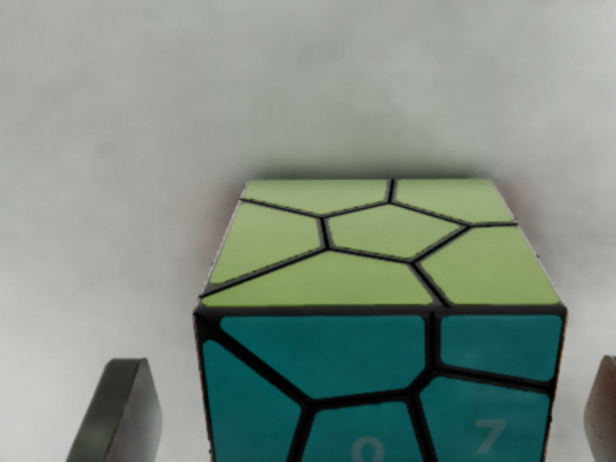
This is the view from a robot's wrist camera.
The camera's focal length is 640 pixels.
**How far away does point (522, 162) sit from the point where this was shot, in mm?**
Roughly 144 mm.

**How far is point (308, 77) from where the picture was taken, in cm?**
Its depth is about 14.0 cm.

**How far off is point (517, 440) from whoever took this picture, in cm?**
Depth: 10.5 cm.

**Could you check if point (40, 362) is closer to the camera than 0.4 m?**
Yes

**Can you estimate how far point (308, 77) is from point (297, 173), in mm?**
About 22 mm, straight-line.

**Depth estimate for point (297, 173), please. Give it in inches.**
5.9 in, roughly.

